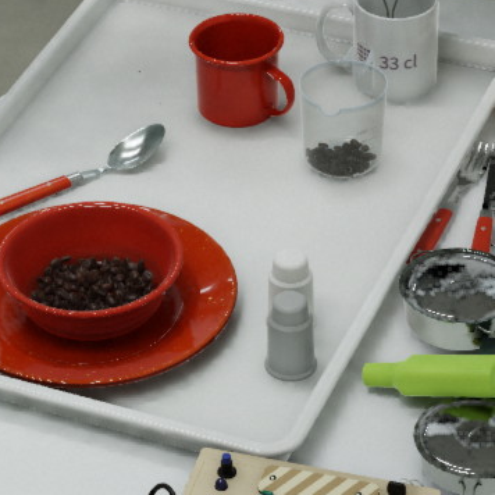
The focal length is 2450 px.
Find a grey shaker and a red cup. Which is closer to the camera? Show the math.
Grey shaker: at (295, 348), depth ≈ 203.3 cm
Red cup: at (223, 46), depth ≈ 239.4 cm
Compare the depths: 203.3 < 239.4
Closer: grey shaker
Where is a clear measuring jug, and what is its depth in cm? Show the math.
Position in the image: (328, 117)
Opposite edges: (343, 60), (343, 177)
Span in pixels = 177 − 60 = 117 px
Actual span ≈ 11.2 cm
Distance from the camera = focal length × actual span ÷ span in pixels = 2450 × 11.2 ÷ 117 = 234.5 cm
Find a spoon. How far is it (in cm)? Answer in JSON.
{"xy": [150, 134], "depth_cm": 233.1}
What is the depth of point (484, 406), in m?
1.977
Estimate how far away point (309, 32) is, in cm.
248.8
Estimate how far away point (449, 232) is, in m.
2.213
